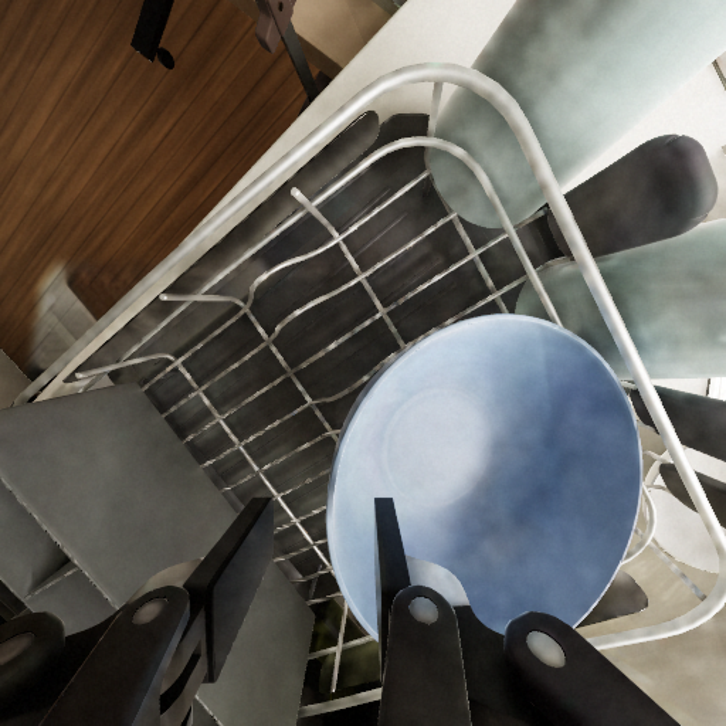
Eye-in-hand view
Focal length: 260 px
[request] Along the tool's pointing axis, how far past the tip is the surface at 704,606?
[reply] about 0.043 meters
[request] side-to-side offset of the dish rack at 606,206 from fingertips
[reply] 0.122 meters to the right
[request] How far sideways, vertically and forward or back is the surface at 603,451 from the tool tip?
[reply] 0.158 meters to the right, 0.002 meters up and 0.062 meters forward
[request] L/R offset to the surface at 23,477 from the tips?
[reply] 0.177 meters to the left
[request] If the end effector travels 0.04 meters straight along where it's pointed, does it stop short of the dish rack at 606,206? Reply YES or NO.
[reply] NO
[request] What's the lateral misalignment of the surface at 704,606 relative to the jaws?
[reply] 0.197 meters to the right
